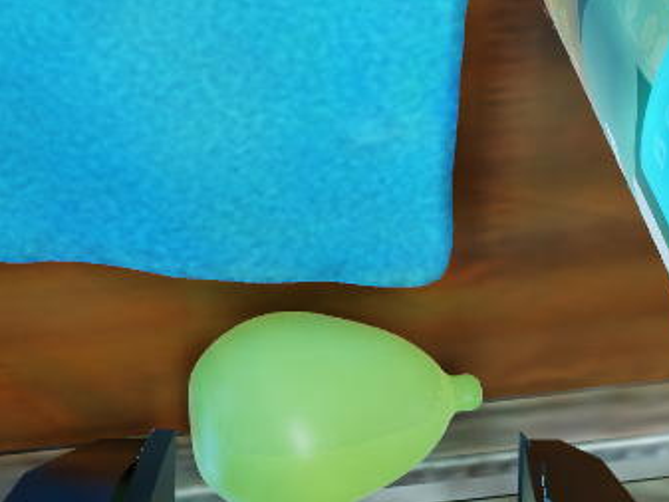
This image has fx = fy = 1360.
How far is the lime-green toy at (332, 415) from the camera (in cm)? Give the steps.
Actual span ≈ 4.0 cm
Edge pixels: (189, 415), (452, 415)
Span in pixels = 452 − 189 = 263 px
Distance = focal length × actual span / span in pixels = 1360 × 4.0 / 263 = 20.7 cm
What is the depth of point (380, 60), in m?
0.19
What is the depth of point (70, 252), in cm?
19.9
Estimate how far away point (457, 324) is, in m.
0.23
